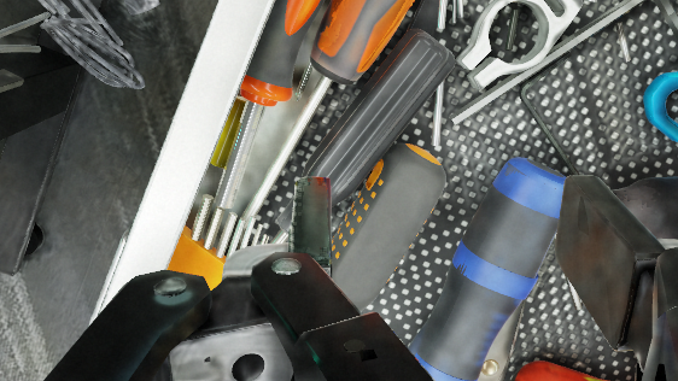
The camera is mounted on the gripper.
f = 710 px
point [333, 11]–the silver round clamp at [561, 15] distance (cm)	9.5
camera range to the silver round clamp at [561, 15] (cm)	28.9
depth to point [310, 87] (cm)	31.3
deeper object, point [197, 323] vs point [58, 262]	point [58, 262]
Euclidean point [235, 5]–point [310, 87] (cm)	7.3
point [383, 350] vs point [509, 199] nearer	point [383, 350]
